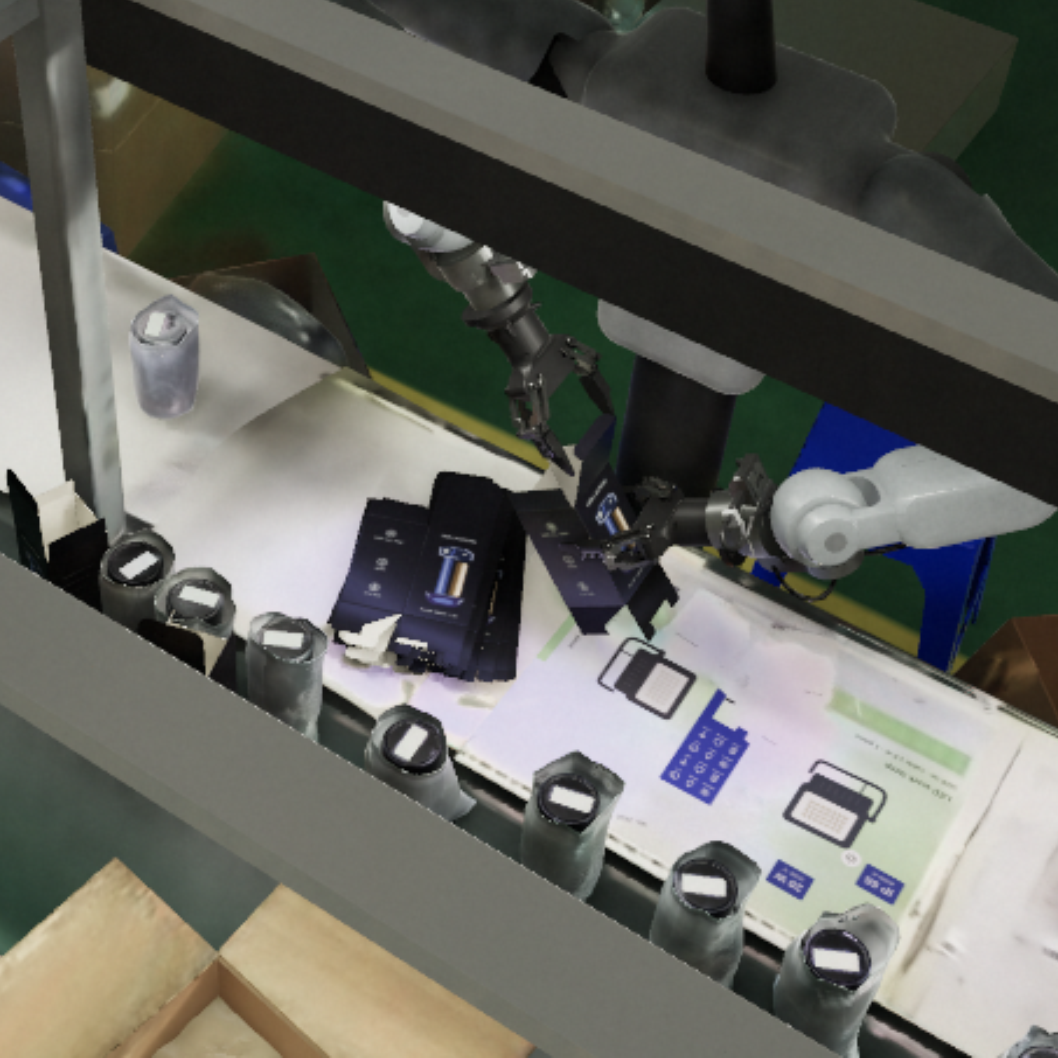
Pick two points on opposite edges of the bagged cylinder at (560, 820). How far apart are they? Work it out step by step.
Actual size ≈ 8.5 cm
Edge pixels: (525, 810), (606, 834)
Size in pixels = sqrt((606 - 525)^2 + (834 - 810)^2) = 84 px
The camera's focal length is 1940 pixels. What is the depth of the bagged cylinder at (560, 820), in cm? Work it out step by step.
Distance = focal length * actual size / size in pixels = 1940 * 8.5 / 84 = 196.3 cm
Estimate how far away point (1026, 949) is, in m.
1.954
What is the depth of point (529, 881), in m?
1.141
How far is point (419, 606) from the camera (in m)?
2.207
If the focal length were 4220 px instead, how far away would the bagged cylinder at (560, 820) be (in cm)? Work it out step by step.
Distance = focal length * actual size / size in pixels = 4220 * 8.5 / 84 = 427.0 cm
